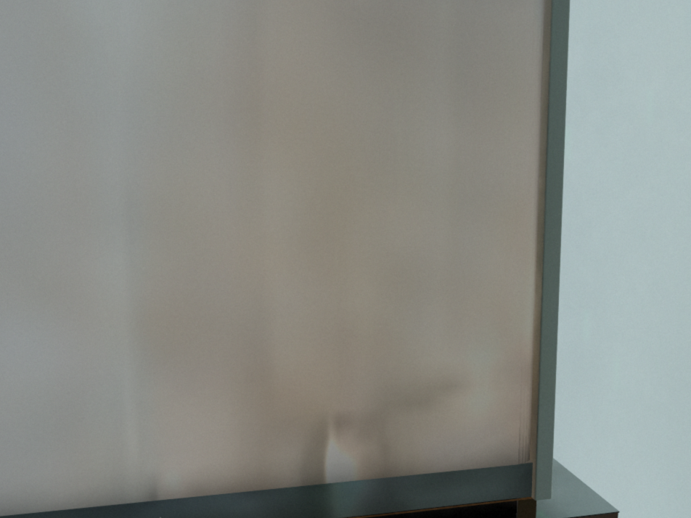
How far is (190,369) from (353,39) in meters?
0.470

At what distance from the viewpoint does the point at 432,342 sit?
0.982m

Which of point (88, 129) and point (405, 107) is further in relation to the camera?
point (405, 107)

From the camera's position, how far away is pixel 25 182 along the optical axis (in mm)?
846

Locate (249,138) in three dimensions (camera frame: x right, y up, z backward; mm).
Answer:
(-120, 151, -894)

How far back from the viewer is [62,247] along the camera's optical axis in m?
0.864

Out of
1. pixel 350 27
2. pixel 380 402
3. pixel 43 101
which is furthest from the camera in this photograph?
pixel 380 402

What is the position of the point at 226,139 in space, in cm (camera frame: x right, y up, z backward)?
(-14.7, 14.8, -88.9)

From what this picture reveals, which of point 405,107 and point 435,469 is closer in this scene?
point 405,107

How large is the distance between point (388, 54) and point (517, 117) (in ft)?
0.651

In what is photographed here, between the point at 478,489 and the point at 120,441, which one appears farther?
the point at 478,489

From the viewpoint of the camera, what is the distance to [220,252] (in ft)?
2.969

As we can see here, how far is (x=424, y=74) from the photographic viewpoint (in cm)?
93.1

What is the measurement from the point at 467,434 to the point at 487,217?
310 millimetres

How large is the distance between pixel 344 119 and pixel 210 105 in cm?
16.9

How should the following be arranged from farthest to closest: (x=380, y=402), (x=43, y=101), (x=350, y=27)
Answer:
(x=380, y=402) → (x=350, y=27) → (x=43, y=101)

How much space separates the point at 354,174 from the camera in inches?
36.57

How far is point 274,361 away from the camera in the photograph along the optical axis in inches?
36.95

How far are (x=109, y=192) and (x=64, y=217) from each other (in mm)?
60

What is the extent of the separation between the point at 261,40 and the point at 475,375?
0.533m

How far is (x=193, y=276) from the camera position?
35.51 inches

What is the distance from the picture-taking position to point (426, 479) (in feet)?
3.306

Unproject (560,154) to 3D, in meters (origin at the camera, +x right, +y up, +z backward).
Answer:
(0.295, 0.144, -0.974)
